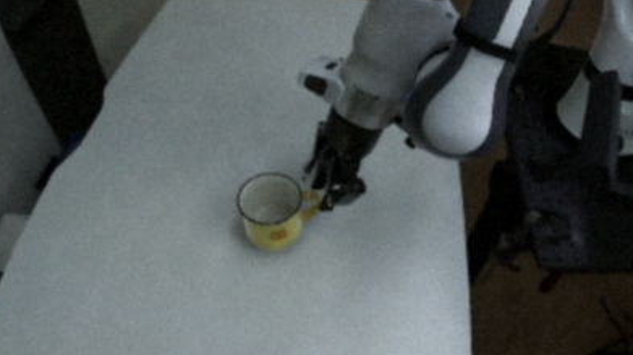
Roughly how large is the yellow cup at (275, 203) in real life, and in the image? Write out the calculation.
Real span ≈ 10.8 cm
Opposite edges: (249, 236), (294, 181)
Span in the image = sqrt((294 - 249)^2 + (236 - 181)^2) = 71 px
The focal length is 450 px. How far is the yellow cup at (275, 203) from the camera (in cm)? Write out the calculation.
Distance = focal length * real span / span in the image = 450 * 10.8 / 71 = 68.5 cm
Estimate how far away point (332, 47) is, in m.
1.035
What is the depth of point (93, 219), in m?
0.730
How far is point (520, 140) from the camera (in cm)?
79.3
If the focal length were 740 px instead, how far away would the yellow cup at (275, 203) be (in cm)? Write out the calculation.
Distance = focal length * real span / span in the image = 740 * 10.8 / 71 = 112.6 cm
